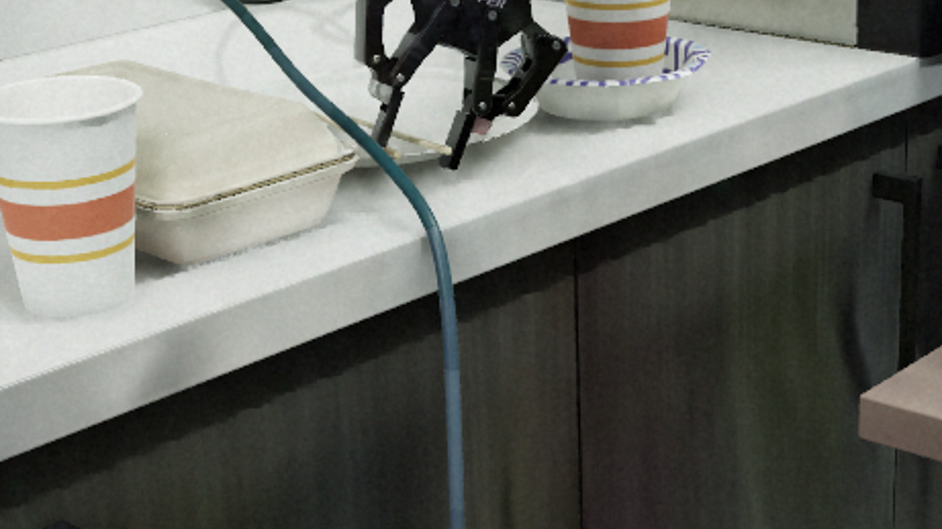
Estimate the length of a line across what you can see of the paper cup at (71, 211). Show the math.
Physical span ≈ 13.4 cm
Opposite edges: (71, 76), (71, 316)
Span in pixels = 316 - 76 = 240 px
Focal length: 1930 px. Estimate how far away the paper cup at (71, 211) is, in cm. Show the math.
Depth = focal length · physical span / span in pixels = 1930 · 13.4 / 240 = 107.8 cm
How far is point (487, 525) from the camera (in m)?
1.259
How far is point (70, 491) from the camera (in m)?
1.004
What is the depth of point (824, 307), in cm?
151.1
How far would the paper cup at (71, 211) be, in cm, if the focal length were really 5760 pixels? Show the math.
Depth = focal length · physical span / span in pixels = 5760 · 13.4 / 240 = 321.6 cm
